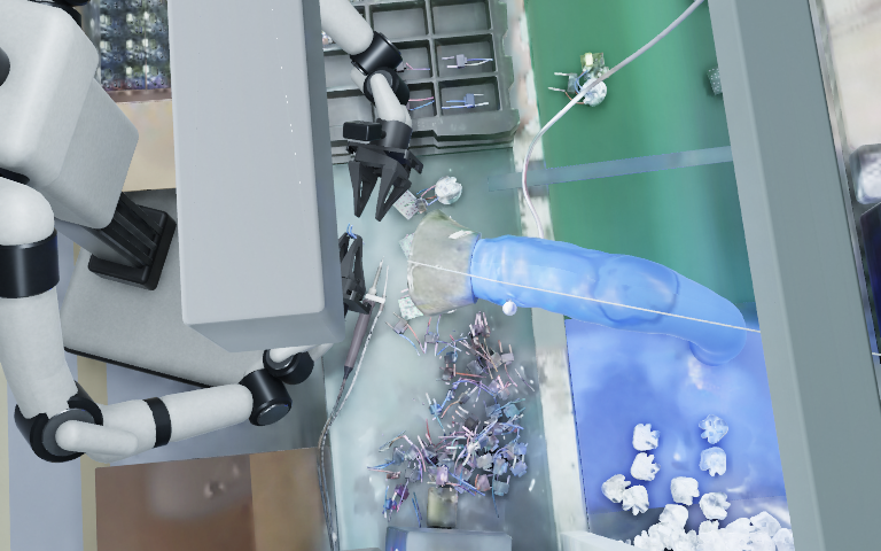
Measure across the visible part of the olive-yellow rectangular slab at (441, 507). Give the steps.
Actual size ≈ 5.7 cm
Endpoints: (440, 526), (443, 488)
Size in pixels = √((443 - 440)² + (526 - 488)²) = 38 px
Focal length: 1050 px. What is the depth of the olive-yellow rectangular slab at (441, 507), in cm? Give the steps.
Distance from the camera = focal length · actual size / size in pixels = 1050 · 5.7 / 38 = 157.5 cm
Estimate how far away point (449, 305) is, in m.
1.447
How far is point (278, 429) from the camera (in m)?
2.364
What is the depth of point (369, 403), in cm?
162.8
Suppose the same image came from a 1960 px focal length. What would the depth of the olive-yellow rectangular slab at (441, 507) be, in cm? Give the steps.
Distance from the camera = focal length · actual size / size in pixels = 1960 · 5.7 / 38 = 294.0 cm
